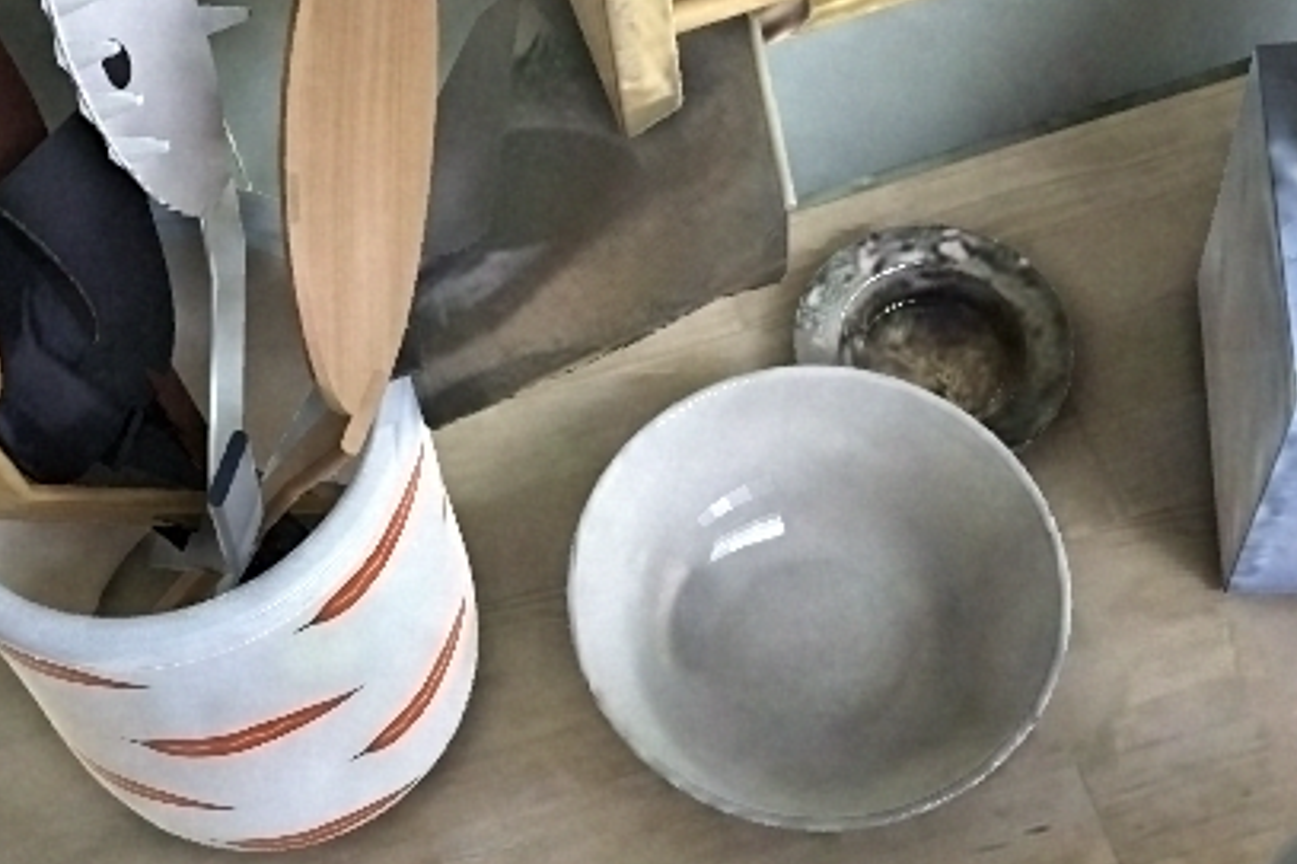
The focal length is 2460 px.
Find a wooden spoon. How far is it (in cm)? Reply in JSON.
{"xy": [333, 205], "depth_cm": 56.8}
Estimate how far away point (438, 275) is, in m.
0.634
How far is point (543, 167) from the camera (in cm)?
62.4
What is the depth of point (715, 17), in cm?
59.1
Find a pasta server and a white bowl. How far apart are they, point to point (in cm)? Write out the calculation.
Pasta server: at (141, 49), depth: about 62.2 cm
White bowl: at (804, 597), depth: about 76.2 cm
Offset across the image: about 25.1 cm
Depth offset = 76.2 - 62.2 = 14.0 cm
Distance = sqrt(offset across the image^2 + depth offset^2) = sqrt(25.1^2 + 14.0^2) = 28.7 cm
